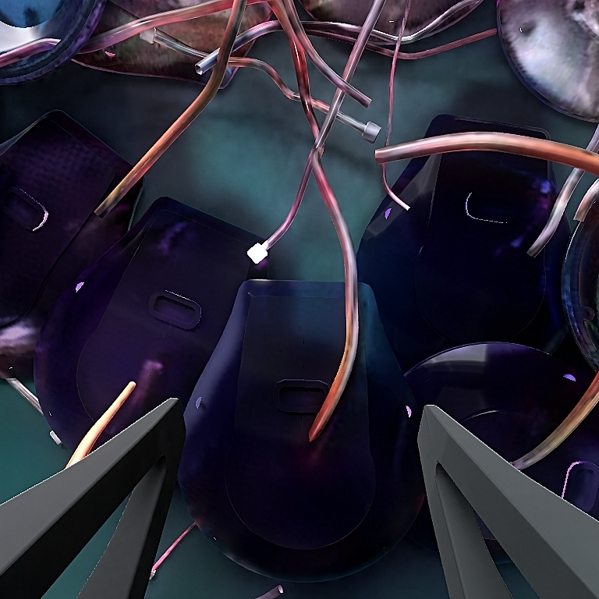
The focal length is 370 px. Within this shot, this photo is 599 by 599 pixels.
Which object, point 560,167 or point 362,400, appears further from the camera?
point 560,167

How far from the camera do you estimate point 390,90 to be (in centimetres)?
14.8

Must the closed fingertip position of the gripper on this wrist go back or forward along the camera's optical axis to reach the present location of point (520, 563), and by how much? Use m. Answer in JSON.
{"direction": "back", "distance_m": 0.048}

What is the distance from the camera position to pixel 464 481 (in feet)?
0.254

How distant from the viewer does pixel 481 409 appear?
0.459ft

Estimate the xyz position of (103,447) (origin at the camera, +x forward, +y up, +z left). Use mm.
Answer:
(76, -30, 40)

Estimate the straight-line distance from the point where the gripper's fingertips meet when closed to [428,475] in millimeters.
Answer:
36

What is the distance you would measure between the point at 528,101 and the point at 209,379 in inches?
7.06

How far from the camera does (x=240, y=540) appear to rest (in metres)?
0.137

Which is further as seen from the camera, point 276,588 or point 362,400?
point 276,588

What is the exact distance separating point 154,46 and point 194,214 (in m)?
0.072

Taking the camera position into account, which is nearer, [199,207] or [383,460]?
[383,460]

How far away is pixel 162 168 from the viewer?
0.166 metres

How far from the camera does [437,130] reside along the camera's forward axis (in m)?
0.156

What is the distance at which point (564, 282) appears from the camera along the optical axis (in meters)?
0.144

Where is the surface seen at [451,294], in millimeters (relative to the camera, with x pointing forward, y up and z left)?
(150, 2, -61)

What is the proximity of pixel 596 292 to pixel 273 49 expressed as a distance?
0.172 metres

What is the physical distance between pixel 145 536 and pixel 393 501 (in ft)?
0.285

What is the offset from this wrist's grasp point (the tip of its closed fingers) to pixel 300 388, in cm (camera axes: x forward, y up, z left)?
(2.4, 0.3, 0.0)

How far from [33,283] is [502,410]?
0.189 metres

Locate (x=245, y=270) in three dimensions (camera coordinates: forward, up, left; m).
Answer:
(0.150, 0.012, 0.022)

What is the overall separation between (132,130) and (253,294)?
98mm

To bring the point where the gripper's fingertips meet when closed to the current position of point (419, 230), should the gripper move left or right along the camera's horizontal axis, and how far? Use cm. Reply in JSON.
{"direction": "right", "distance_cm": 4.8}

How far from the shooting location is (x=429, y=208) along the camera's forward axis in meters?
0.151

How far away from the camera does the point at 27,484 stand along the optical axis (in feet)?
0.552
